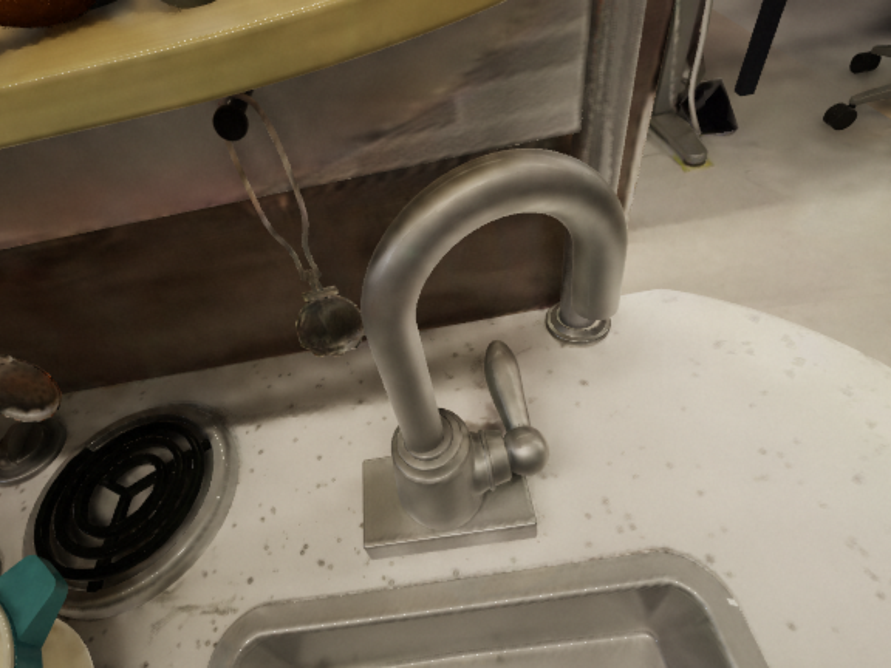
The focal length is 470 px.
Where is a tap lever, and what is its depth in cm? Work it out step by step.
Pixel: (520, 455)
Endpoints: (493, 340), (524, 475)
Span in the image = √((524 - 493)² + (475 - 340)²) = 139 px
True span ≈ 7.4 cm
Distance from the camera = focal length × true span / span in the image = 470 × 7.4 / 139 = 25.0 cm
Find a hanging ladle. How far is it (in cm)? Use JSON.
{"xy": [319, 328], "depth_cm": 27.2}
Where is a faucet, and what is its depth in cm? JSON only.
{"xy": [467, 507], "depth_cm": 23.1}
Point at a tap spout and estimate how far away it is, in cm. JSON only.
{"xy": [472, 194], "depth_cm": 13.1}
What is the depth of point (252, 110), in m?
0.210
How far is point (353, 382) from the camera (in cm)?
33.9
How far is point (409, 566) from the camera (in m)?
0.251
